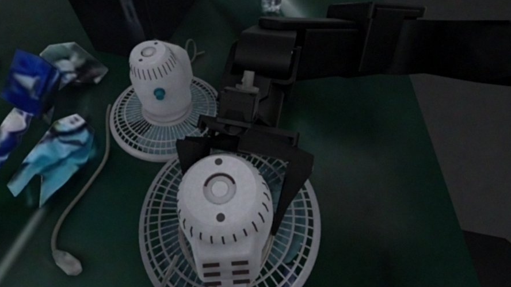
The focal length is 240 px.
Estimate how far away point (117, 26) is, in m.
0.576
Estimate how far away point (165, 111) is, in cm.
43.9
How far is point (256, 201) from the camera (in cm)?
17.3
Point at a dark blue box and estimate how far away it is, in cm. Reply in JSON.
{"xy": [32, 72], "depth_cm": 49.5}
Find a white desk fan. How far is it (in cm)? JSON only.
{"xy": [225, 243], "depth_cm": 17.3}
